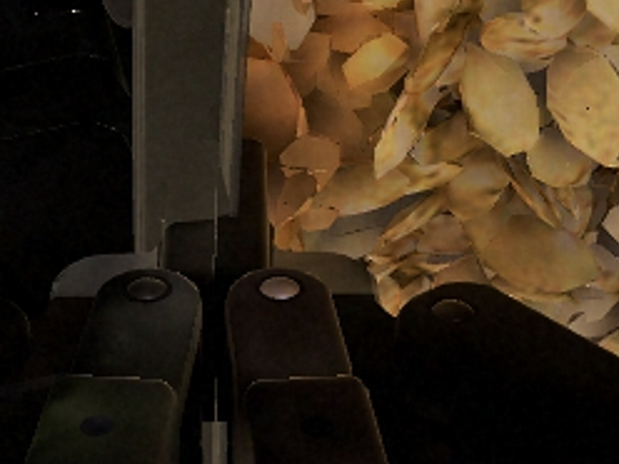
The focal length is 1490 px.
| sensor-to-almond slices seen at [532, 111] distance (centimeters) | 21.9 |
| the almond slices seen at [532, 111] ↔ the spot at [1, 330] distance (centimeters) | 9.4 |
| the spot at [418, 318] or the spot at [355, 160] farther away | spot at [355, 160] |
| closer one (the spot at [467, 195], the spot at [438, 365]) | spot at [438, 365] |
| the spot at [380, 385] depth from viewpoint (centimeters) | 16.0 |
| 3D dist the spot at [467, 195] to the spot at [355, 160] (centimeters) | 2.1 |
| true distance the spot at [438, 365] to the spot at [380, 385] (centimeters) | 0.7 |
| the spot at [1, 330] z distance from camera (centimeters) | 15.7 |
